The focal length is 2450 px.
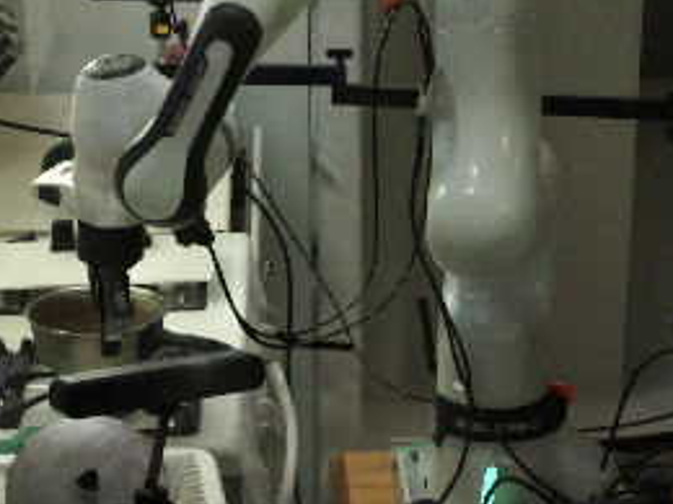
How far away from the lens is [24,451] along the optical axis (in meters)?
2.355

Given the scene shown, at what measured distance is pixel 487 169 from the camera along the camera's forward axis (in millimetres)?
2292

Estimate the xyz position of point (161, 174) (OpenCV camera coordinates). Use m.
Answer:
(-0.175, -0.078, 2.463)

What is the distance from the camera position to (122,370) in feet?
6.123

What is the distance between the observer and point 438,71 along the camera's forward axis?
232.2 centimetres

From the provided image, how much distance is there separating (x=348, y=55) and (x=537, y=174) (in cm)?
60.3

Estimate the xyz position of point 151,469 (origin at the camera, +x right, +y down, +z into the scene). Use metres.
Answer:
(-0.137, 0.161, 1.819)

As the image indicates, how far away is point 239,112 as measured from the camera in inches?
162.70

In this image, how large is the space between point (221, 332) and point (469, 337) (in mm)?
715

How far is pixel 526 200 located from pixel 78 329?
2.487 feet

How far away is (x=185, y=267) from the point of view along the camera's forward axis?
317.4 centimetres

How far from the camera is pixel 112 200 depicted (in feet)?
8.512

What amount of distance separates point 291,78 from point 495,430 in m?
0.653

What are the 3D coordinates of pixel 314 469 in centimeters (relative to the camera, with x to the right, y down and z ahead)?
(-3.9, 38.5, 435.1)

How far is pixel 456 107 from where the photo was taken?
7.592 feet

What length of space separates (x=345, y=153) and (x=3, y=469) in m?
1.858

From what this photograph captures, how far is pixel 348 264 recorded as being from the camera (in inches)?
166.37

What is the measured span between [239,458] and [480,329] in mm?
426
